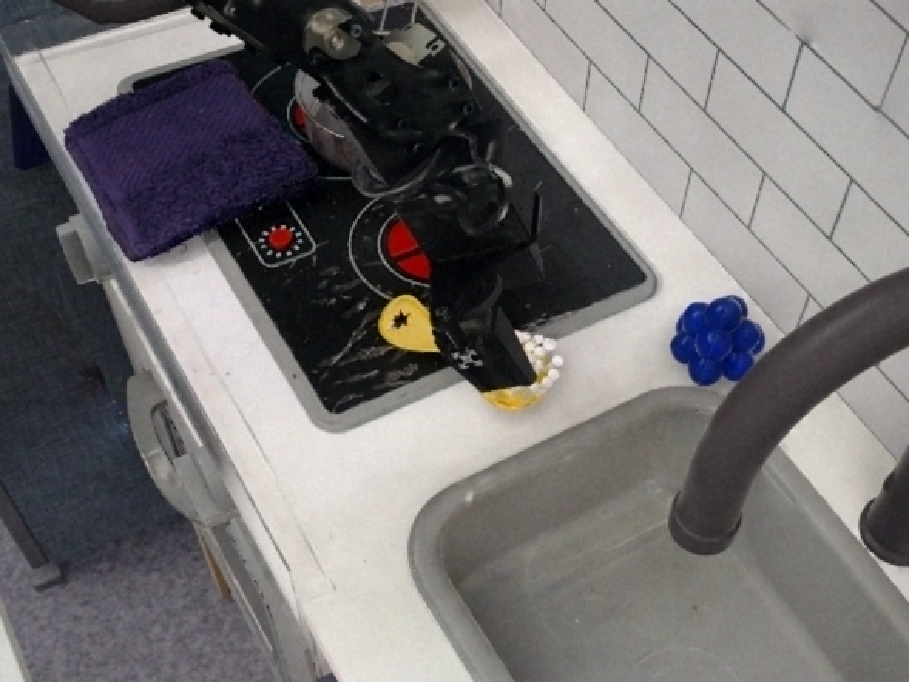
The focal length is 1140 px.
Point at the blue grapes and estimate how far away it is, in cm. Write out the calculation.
Pixel: (715, 347)
Endpoints: (688, 368), (748, 308)
Apparent size = √((748 - 688)² + (368 - 308)²) = 85 px
Real size ≈ 4.2 cm
Depth = focal length · real size / apparent size = 1140 · 4.2 / 85 = 56.3 cm
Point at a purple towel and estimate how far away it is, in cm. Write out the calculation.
Pixel: (176, 190)
Endpoints: (95, 198), (269, 115)
Apparent size = √((269 - 95)² + (198 - 115)²) = 193 px
Real size ≈ 10.2 cm
Depth = focal length · real size / apparent size = 1140 · 10.2 / 193 = 60.2 cm
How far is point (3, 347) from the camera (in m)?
0.93
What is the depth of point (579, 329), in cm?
58.0
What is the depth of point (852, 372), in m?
0.36
